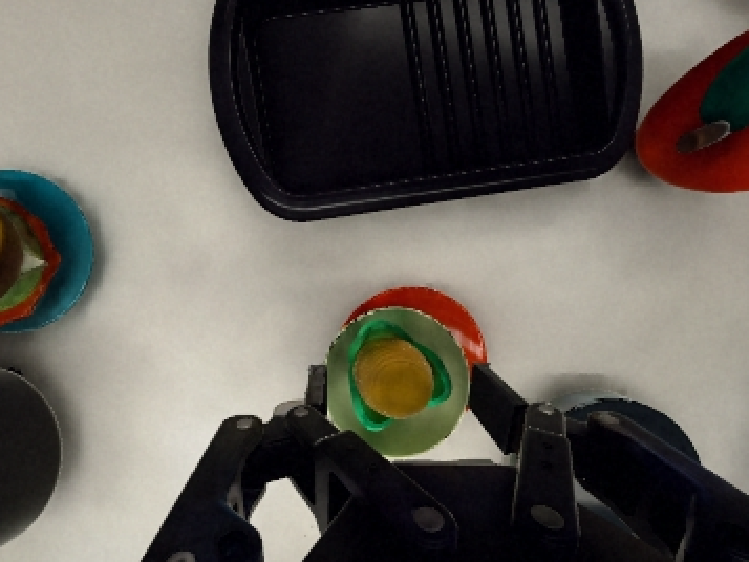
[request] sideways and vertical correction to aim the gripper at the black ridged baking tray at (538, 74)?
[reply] Right: 10.8cm; up: 17.1cm.
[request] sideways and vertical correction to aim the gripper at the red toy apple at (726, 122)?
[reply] Right: 17.4cm; up: 12.6cm.
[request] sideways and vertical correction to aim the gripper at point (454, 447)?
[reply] Right: 5.1cm; down: 7.3cm.
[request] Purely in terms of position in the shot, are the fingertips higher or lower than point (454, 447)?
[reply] Higher.
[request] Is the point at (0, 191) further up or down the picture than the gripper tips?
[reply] Up.
